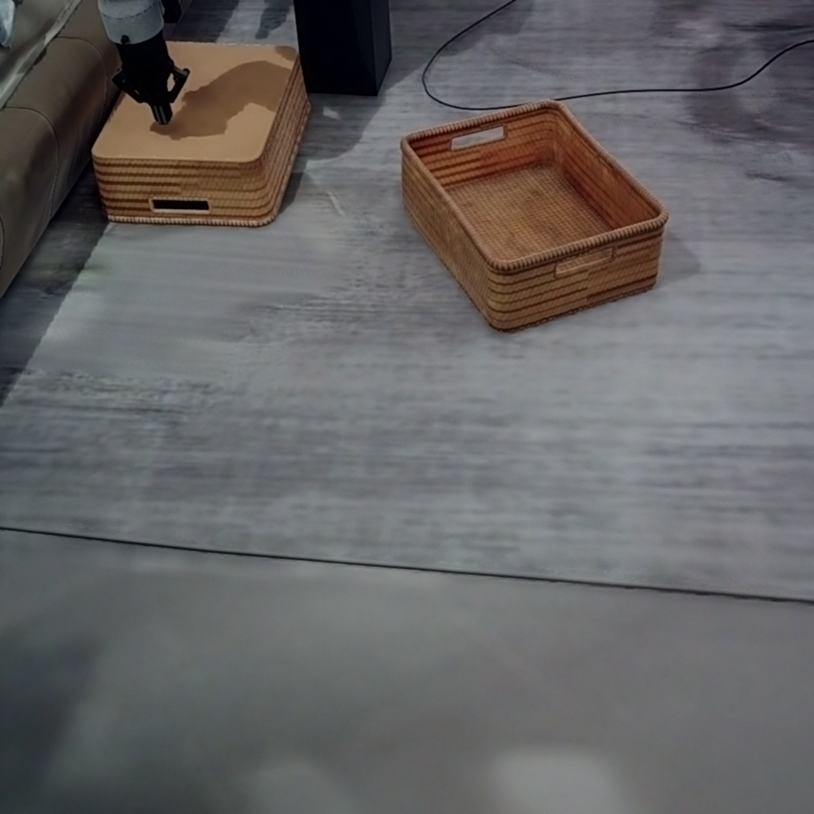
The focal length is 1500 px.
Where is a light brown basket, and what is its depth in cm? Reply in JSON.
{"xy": [229, 86], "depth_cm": 256.7}
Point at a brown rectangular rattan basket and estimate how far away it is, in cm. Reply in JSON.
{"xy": [495, 207], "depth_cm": 245.9}
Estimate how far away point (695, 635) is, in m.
1.80
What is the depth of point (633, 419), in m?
2.08
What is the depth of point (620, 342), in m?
2.20
